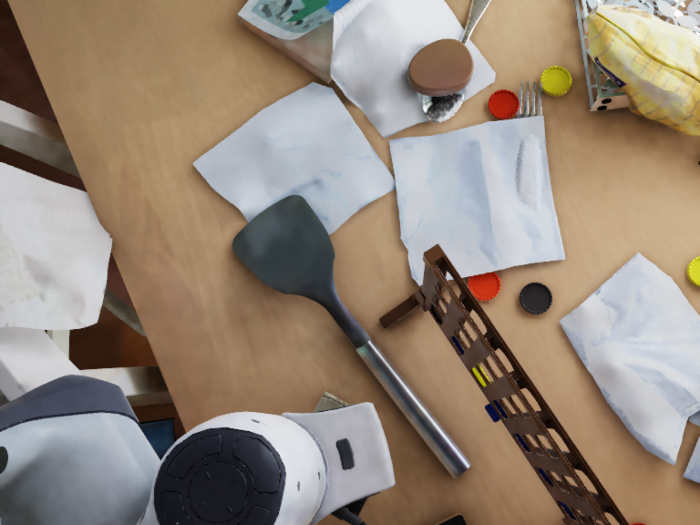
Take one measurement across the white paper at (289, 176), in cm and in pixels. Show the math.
Physical size ~ 15.3 cm
Edges: (241, 211), (358, 127)
Size in the image = sqrt((358 - 241)**2 + (211 - 127)**2) = 144 px
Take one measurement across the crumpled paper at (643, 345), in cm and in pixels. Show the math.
Physical size ~ 14.8 cm
Edges: (599, 288), (695, 412)
Size in the image = sqrt((695 - 599)**2 + (412 - 288)**2) = 157 px
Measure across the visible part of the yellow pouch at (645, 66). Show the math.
Physical size ~ 9.3 cm
Edges: (628, 109), (664, 21)
Size in the image = sqrt((664 - 628)**2 + (109 - 21)**2) = 95 px
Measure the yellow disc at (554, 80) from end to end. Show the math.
Physical size ~ 3.3 cm
Edges: (544, 70), (566, 92)
Size in the image = sqrt((566 - 544)**2 + (92 - 70)**2) = 31 px
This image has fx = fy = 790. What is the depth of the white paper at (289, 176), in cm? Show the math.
Distance from the camera = focal length * physical size / size in the image = 790 * 15.3 / 144 = 83.9 cm
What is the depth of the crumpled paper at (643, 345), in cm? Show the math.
Distance from the camera = focal length * physical size / size in the image = 790 * 14.8 / 157 = 74.5 cm
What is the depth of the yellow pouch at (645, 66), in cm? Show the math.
Distance from the camera = focal length * physical size / size in the image = 790 * 9.3 / 95 = 77.3 cm
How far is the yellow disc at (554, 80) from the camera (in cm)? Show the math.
Distance from the camera = focal length * physical size / size in the image = 790 * 3.3 / 31 = 84.1 cm
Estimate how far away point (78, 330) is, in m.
1.59
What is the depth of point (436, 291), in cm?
63.5
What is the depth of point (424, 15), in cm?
84.7
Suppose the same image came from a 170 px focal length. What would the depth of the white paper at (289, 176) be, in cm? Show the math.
Distance from the camera = focal length * physical size / size in the image = 170 * 15.3 / 144 = 18.1 cm
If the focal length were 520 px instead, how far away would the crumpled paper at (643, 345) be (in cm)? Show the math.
Distance from the camera = focal length * physical size / size in the image = 520 * 14.8 / 157 = 49.0 cm
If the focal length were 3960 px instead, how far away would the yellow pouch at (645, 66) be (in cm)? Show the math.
Distance from the camera = focal length * physical size / size in the image = 3960 * 9.3 / 95 = 387.7 cm
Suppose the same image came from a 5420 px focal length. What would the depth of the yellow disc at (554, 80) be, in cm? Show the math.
Distance from the camera = focal length * physical size / size in the image = 5420 * 3.3 / 31 = 577.0 cm
